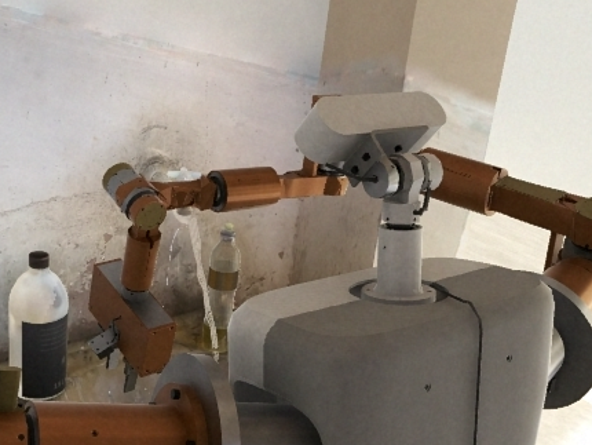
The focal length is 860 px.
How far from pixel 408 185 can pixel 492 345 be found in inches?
6.21

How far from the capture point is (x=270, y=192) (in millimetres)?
1221

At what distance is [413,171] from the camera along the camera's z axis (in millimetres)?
764

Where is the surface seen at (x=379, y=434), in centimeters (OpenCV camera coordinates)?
(6.7, 17.0, 69.0)

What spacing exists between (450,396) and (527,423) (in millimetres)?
132

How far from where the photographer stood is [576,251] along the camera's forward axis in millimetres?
1091

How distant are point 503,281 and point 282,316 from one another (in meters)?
0.24

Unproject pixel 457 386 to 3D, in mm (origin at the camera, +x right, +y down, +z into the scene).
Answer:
(138, 140, 742)

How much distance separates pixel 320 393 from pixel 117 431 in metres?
0.16

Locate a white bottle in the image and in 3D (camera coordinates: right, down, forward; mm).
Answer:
(37,298), at (-402, 118, 1323)

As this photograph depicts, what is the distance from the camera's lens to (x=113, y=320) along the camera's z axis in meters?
1.16

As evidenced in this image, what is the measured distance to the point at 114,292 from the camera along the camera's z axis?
1163 mm

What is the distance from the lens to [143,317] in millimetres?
1129

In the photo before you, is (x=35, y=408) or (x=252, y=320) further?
(x=252, y=320)

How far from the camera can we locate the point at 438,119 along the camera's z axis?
2.701 ft

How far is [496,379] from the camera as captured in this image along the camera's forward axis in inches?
30.57

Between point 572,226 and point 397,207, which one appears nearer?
point 397,207

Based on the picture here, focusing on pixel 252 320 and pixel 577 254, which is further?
pixel 577 254
